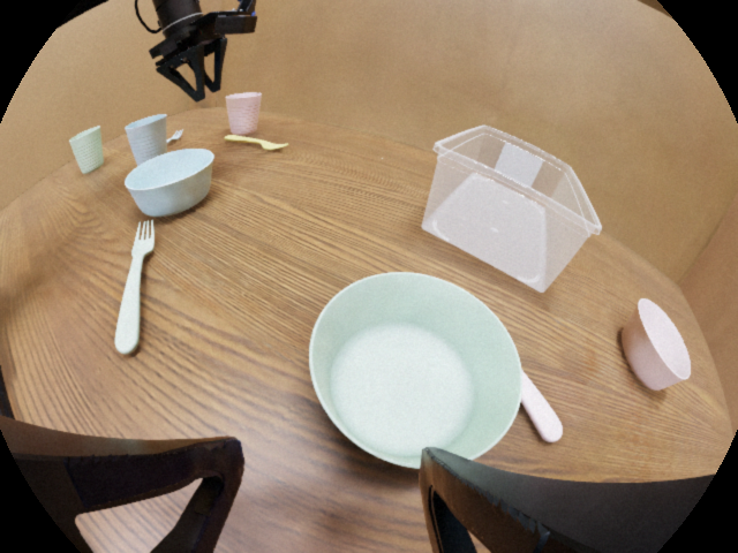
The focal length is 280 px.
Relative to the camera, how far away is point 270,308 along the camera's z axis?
0.647ft

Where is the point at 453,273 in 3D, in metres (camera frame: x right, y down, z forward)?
(0.083, -0.003, 0.260)

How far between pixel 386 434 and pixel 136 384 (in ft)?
0.553

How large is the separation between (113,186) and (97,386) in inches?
14.41

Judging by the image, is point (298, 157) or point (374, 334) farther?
point (298, 157)

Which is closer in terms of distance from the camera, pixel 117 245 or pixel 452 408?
pixel 452 408

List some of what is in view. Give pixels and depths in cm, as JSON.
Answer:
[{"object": "clear plastic container", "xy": [486, 169], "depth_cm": 21.2}, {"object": "pink cup", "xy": [249, 108], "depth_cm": 43.4}, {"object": "pink bowl", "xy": [649, 331], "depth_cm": 22.5}]

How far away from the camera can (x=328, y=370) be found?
0.155 metres

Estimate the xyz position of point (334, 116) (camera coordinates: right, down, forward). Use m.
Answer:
(-0.083, -0.390, 0.592)

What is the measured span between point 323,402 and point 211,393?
8.7cm

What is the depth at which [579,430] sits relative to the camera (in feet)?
0.494

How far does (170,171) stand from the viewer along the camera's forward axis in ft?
0.955

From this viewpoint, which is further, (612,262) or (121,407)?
(612,262)

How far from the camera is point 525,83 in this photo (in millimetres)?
379

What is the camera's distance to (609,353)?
0.212 meters

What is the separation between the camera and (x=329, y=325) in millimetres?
151

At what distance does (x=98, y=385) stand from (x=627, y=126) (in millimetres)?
829

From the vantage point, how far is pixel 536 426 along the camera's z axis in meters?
0.148
